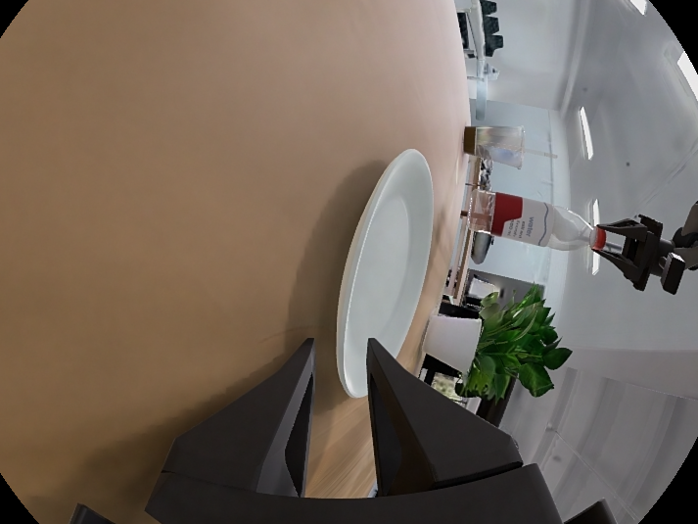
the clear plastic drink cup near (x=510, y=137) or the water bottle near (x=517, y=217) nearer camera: water bottle
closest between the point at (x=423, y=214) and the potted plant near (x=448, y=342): point at (x=423, y=214)
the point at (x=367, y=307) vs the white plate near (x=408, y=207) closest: point at (x=367, y=307)
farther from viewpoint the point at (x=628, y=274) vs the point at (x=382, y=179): point at (x=628, y=274)
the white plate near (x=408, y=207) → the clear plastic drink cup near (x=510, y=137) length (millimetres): 417
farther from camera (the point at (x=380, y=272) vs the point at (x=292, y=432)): point at (x=380, y=272)
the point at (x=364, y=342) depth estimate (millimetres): 168
